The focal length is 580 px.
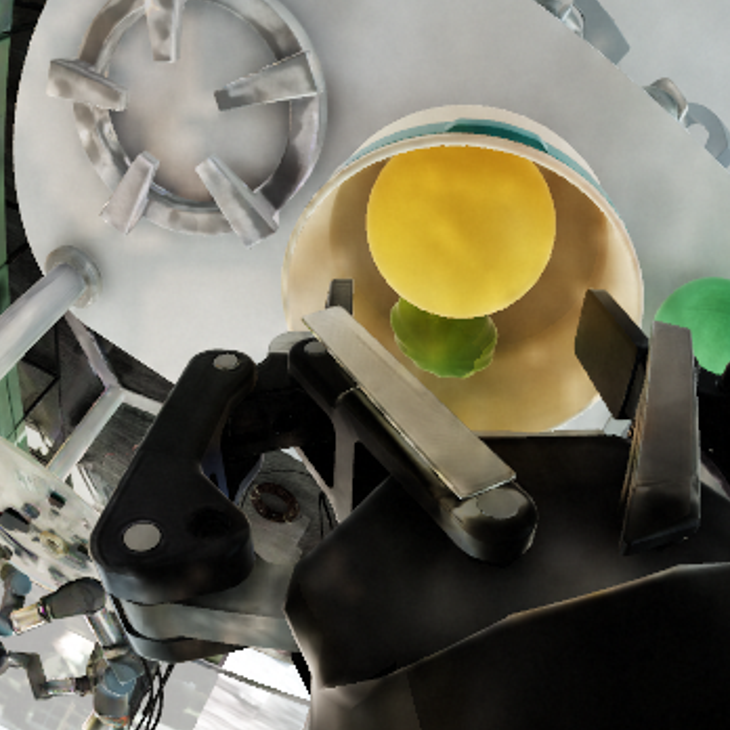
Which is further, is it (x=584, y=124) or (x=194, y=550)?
(x=584, y=124)

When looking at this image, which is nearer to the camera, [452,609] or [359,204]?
[452,609]

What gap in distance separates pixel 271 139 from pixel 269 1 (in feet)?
0.218

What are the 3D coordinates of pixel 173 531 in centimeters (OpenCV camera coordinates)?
(-2.7, 2.4, 7.7)

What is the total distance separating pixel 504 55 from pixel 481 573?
20.7 cm

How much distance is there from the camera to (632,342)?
0.132 metres

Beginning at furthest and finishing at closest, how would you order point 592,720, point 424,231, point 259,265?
1. point 259,265
2. point 424,231
3. point 592,720

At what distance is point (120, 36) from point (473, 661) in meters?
0.287

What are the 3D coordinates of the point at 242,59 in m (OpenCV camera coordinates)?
(-0.055, -0.135, 0.231)

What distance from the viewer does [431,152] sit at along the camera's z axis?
0.171 meters

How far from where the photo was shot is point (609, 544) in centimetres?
7.8

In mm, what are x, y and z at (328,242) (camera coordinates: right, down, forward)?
(-15, -50, 237)

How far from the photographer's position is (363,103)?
0.769ft

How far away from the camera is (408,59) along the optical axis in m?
0.218

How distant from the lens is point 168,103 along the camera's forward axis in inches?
9.86

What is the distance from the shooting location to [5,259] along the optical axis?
1.574 m

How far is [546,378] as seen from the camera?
0.763 ft

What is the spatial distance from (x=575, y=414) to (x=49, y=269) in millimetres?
306

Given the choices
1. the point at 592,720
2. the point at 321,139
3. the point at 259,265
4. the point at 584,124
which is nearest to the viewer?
the point at 592,720

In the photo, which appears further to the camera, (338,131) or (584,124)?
(338,131)

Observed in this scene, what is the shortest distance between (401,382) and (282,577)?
3.7cm

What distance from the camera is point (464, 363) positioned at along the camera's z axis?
22.5 centimetres

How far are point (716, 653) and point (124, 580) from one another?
7.0cm
